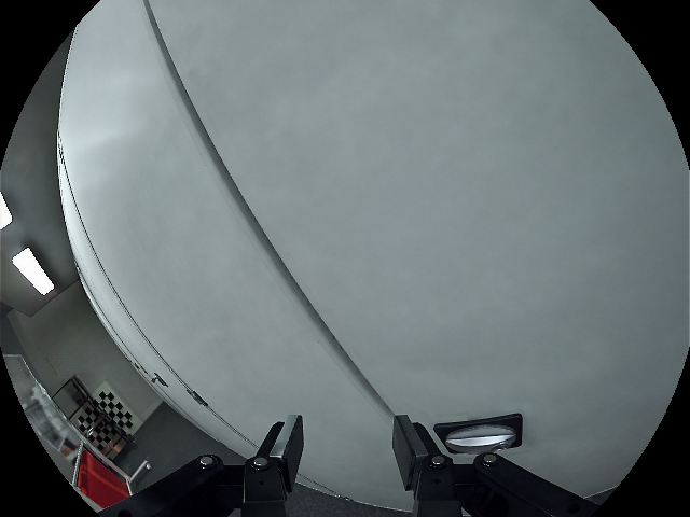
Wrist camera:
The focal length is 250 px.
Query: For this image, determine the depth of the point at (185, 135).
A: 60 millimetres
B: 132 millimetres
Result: B
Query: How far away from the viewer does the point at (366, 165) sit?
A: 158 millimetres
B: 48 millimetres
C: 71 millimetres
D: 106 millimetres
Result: D
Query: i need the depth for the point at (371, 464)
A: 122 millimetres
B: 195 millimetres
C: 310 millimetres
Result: C
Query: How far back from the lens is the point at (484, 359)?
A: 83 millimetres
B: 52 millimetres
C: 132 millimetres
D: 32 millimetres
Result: C
